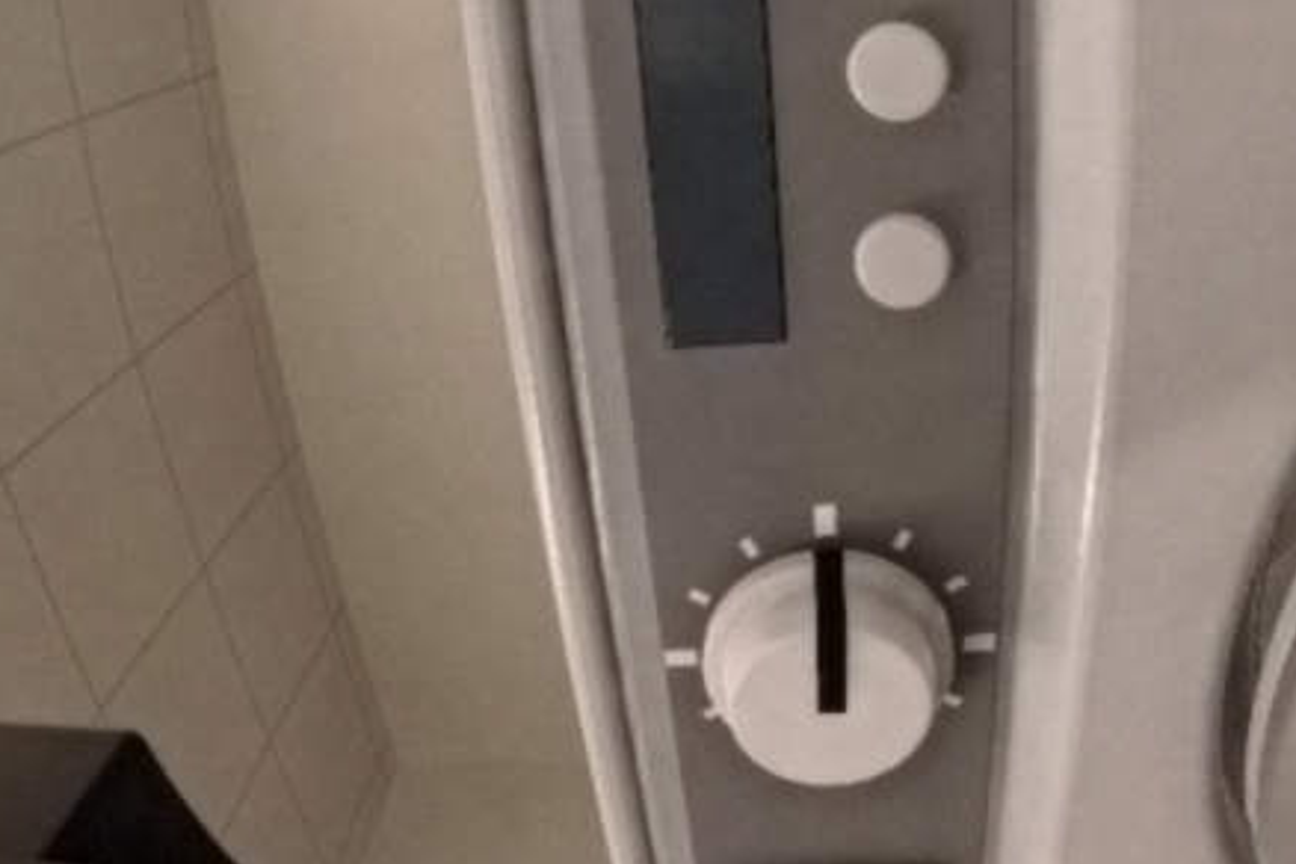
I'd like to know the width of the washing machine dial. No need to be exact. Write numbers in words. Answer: Five centimetres.
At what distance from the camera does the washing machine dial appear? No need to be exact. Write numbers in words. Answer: Twenty centimetres.
